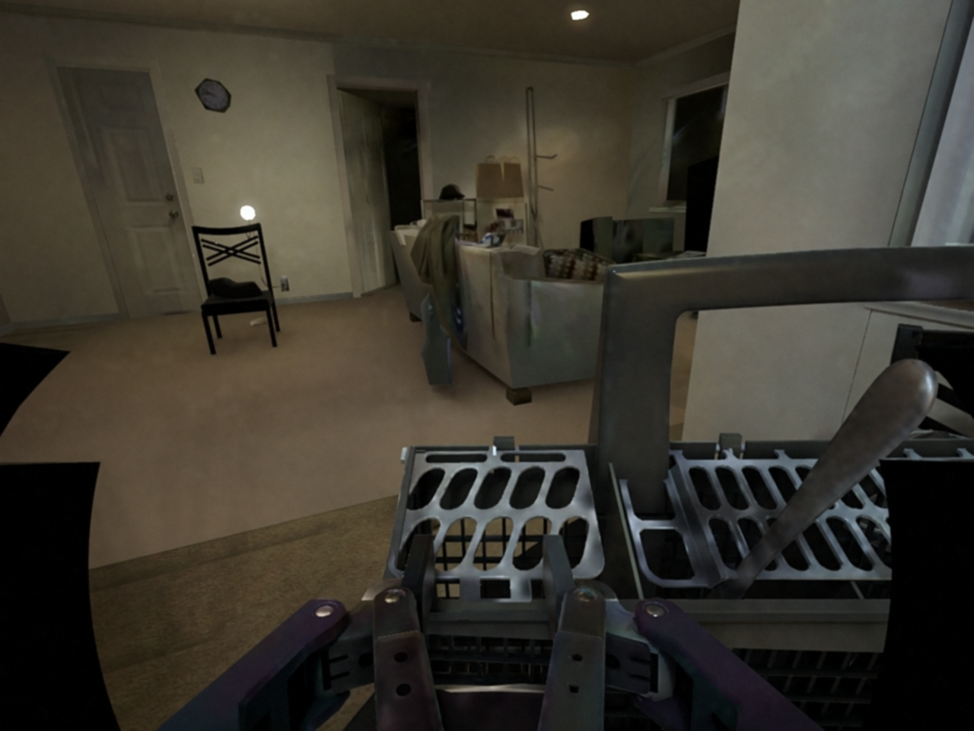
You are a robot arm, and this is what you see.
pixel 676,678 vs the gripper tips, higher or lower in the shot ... Lower
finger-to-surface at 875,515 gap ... 16.6 centimetres
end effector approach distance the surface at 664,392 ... 4.3 centimetres
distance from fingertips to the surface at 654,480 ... 9.3 centimetres
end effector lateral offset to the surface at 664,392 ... Right: 8.3 centimetres
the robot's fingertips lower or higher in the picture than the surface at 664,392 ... Lower
